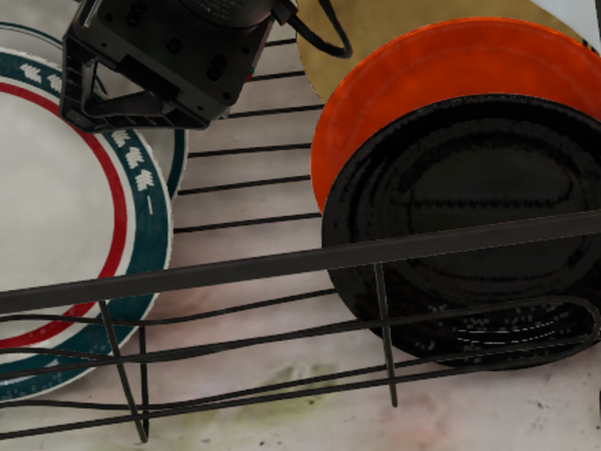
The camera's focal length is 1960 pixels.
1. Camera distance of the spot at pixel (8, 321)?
35.6 inches
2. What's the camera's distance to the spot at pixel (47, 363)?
36.7 inches
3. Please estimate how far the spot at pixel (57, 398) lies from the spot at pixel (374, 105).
8.0 inches
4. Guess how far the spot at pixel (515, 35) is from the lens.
33.8 inches
